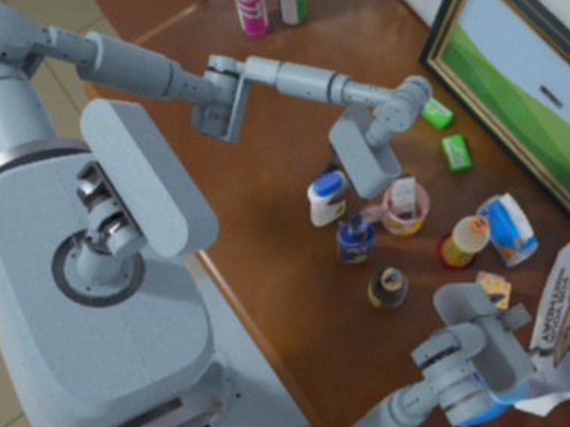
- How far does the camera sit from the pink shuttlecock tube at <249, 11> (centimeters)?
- around 138.8cm
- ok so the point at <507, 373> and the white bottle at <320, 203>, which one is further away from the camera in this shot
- the white bottle at <320, 203>
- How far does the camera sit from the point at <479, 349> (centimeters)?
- around 74.0cm
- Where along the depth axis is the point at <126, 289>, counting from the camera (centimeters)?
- around 62.4cm
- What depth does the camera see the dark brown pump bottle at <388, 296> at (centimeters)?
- around 113.3cm
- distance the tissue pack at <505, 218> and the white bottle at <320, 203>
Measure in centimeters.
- around 39.5cm
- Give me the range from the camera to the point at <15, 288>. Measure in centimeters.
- around 57.9cm
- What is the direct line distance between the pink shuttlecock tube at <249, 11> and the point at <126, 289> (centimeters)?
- around 94.9cm
